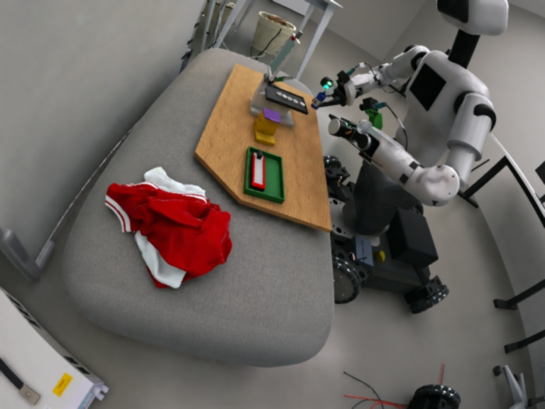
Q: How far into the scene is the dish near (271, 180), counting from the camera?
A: 57.2 centimetres from the camera.
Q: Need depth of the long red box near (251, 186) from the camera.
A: About 51.8 centimetres.
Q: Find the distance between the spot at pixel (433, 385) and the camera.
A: Maybe 71.2 centimetres.
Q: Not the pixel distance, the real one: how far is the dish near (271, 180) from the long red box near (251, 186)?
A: Looks like 6.8 centimetres.
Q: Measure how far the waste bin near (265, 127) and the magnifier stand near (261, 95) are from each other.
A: roughly 11.4 centimetres
